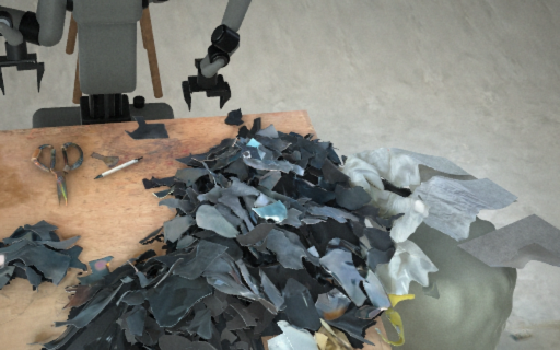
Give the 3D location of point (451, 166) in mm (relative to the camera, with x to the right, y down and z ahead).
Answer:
(448, -21, 3060)

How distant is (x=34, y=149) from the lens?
3.016 meters

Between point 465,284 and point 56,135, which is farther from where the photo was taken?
point 56,135

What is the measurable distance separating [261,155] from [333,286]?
1.311 ft

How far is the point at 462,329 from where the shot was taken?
2.897 m

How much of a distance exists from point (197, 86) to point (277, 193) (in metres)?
0.574

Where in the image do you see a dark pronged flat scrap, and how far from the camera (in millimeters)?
(143,128), 3110 millimeters

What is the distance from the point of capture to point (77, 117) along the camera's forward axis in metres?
3.894

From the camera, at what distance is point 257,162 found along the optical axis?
9.627 feet

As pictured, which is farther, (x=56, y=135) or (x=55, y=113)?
(x=55, y=113)

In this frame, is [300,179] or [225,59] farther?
[225,59]

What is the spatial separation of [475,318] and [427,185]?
1.154 ft

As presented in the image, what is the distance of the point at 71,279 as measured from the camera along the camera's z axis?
2707 mm

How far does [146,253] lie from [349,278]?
0.480 metres

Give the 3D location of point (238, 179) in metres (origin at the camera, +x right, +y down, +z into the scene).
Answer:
(-0.101, 0.012, 2.883)

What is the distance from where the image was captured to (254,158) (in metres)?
2.934

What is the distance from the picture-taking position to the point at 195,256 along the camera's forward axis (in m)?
2.643

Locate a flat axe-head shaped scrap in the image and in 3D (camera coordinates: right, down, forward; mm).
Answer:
[107, 161], at (-443, -35, 3005)

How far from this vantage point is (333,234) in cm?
281.7

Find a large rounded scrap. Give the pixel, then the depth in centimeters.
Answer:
(210,221), 270.1 centimeters
